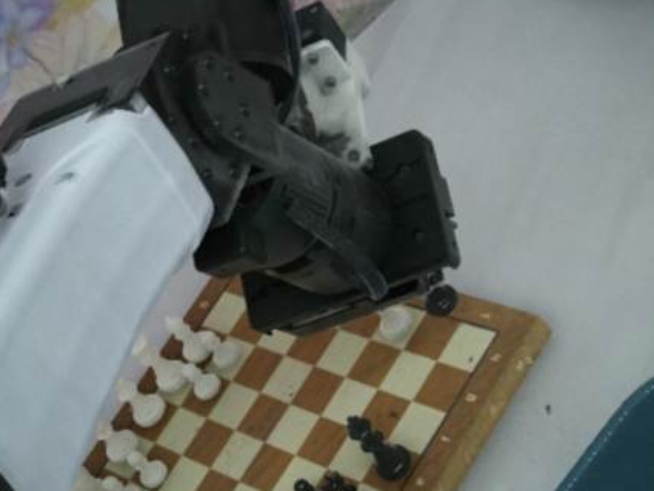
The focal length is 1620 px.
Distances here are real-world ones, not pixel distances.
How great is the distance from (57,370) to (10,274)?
0.101 ft

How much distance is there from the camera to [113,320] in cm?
48.5

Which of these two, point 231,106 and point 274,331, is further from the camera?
point 274,331

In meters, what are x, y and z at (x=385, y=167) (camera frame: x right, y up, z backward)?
(0.026, 0.034, -0.709)

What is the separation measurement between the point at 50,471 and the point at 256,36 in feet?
0.85

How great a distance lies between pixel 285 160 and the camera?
0.59 m

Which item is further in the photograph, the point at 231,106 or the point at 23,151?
the point at 231,106

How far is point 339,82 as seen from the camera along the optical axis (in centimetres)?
74.7

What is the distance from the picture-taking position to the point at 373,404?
0.85 metres

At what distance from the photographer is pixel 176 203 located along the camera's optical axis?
527 mm

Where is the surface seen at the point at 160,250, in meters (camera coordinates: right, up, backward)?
(-0.053, -0.002, -0.517)

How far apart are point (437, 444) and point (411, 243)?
0.16 m

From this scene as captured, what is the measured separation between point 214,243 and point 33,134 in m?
0.09

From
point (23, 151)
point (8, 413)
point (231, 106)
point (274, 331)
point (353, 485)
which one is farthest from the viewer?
point (274, 331)

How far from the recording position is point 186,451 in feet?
2.98

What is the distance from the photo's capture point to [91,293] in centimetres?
47.8

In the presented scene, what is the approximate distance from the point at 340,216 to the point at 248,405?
10.58 inches

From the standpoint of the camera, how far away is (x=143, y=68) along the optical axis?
1.773 ft

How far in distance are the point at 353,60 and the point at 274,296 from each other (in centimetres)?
12.1

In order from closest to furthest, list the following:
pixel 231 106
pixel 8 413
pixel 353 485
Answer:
pixel 8 413
pixel 231 106
pixel 353 485

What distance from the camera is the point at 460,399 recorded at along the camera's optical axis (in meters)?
0.82

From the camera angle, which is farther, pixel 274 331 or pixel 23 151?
pixel 274 331

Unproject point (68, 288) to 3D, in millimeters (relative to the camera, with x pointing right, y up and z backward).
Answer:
(-75, -12, -469)
